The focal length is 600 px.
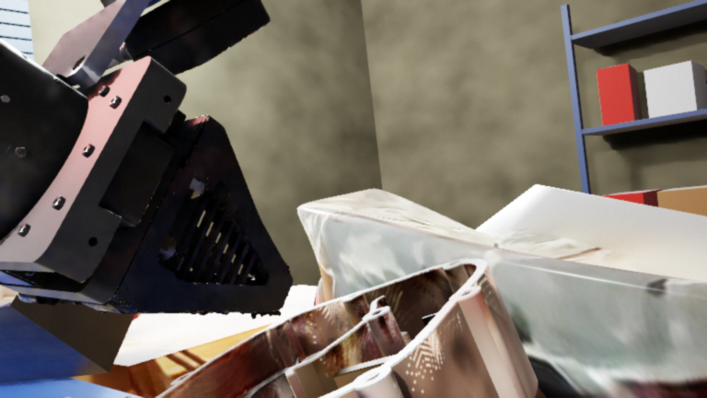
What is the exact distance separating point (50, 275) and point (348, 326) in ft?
0.714

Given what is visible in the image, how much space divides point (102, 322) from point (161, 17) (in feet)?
2.398

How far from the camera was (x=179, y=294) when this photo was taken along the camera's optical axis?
18.6 cm

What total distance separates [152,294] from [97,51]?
0.074m

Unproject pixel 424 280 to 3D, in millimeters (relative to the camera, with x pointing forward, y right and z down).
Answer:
(343, 41, 47)

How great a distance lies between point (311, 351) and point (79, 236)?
25.1cm

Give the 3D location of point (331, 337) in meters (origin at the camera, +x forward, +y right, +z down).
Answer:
(0.378, -0.014, 0.087)

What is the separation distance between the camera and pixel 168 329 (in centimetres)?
111.9

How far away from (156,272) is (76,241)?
1.20 inches

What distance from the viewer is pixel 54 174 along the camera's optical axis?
0.168 meters

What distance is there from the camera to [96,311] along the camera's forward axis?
2.692ft

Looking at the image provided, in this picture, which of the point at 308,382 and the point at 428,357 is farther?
the point at 308,382

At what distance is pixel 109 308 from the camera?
16.8 centimetres

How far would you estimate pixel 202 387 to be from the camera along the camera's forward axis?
33.9 centimetres

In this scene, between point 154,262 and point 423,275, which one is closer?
point 154,262

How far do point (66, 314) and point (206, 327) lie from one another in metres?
0.361

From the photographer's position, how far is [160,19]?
20.3 cm

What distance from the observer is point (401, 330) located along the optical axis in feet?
1.162

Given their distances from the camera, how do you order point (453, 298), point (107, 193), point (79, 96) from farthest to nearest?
point (453, 298) > point (79, 96) > point (107, 193)

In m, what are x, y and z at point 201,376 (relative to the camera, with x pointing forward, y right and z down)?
(0.341, -0.087, 0.101)

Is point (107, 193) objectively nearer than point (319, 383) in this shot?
Yes

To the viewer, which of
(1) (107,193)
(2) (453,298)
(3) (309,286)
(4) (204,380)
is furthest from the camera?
(3) (309,286)

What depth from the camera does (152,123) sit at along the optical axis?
166mm
